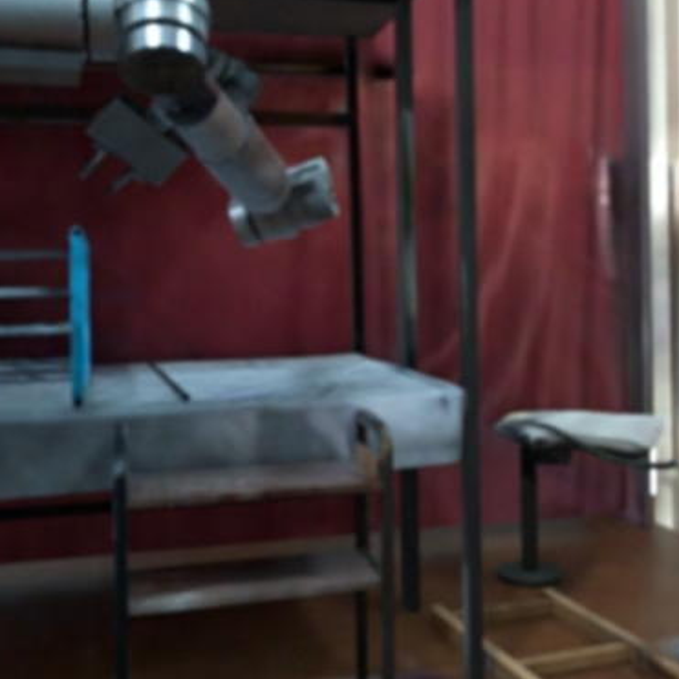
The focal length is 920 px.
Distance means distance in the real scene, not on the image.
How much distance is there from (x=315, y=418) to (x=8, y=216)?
3.144 feet

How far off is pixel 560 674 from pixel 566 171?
119.5 centimetres

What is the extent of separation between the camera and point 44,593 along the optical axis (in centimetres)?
192.3

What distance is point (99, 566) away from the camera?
209.3cm

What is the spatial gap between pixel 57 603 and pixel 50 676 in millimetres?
347

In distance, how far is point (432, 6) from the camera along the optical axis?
6.935ft

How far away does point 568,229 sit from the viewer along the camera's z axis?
2.214 meters

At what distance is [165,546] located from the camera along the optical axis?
2.068 m

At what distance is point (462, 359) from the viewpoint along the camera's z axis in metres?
1.432

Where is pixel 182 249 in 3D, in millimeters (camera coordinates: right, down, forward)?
(-347, -202, 2030)

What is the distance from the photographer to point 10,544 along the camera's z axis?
199.6cm

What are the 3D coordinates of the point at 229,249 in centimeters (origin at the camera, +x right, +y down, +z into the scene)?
(-24.5, -20.4, 205.3)

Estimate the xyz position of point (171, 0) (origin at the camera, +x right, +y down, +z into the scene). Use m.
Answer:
(-0.180, -0.363, 0.964)

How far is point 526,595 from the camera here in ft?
6.051

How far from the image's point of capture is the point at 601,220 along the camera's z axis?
2.251 m

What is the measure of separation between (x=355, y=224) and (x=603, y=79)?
749 mm

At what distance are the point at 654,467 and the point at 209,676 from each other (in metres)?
0.877
